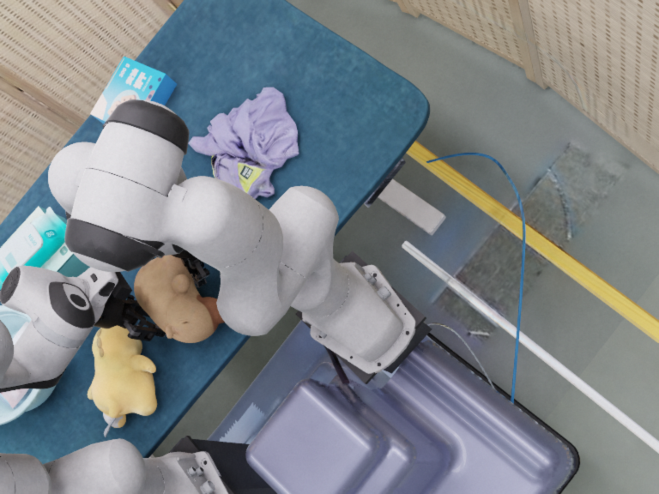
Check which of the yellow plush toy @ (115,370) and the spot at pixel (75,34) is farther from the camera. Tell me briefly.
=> Farther: the spot at pixel (75,34)
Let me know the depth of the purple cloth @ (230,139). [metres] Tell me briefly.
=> Maybe 1.69 metres.
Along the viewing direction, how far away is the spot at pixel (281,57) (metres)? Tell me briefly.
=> Somewhere near 1.76 metres.
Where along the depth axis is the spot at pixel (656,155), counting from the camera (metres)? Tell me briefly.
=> Looks like 1.98 metres.
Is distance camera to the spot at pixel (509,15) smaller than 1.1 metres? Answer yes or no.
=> No
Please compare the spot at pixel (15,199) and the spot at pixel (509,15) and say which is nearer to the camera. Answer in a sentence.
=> Pretty sure it's the spot at pixel (509,15).
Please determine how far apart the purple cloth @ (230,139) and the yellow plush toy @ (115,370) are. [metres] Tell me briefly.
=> Just about 0.54 metres.
